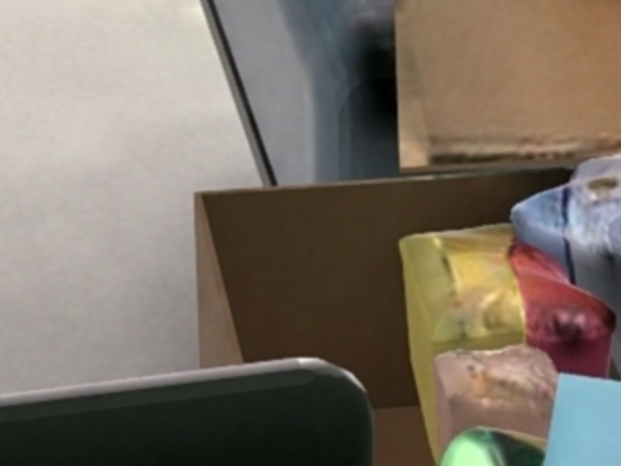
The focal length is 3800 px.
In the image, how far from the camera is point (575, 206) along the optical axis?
2.26 meters

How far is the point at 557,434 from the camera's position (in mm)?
2077

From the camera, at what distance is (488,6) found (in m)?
2.38

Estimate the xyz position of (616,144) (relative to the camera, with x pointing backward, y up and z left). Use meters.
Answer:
(-2.322, 0.054, -0.187)

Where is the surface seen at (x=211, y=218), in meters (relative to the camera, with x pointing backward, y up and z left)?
(-2.298, 0.009, 0.060)

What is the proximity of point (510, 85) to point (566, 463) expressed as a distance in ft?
1.16

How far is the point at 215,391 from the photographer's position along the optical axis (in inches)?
51.69

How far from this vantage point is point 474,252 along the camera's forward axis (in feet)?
7.44

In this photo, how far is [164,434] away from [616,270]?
966mm

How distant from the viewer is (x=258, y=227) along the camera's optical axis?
230.5 centimetres

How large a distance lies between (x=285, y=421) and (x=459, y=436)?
2.854 feet

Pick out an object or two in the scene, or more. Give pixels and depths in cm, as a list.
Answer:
- light blue block [618, 443]: 206.9 cm

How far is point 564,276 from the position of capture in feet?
7.43

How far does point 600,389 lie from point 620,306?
16.9cm

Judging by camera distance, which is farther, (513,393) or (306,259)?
(306,259)

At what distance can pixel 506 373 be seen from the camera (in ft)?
7.17
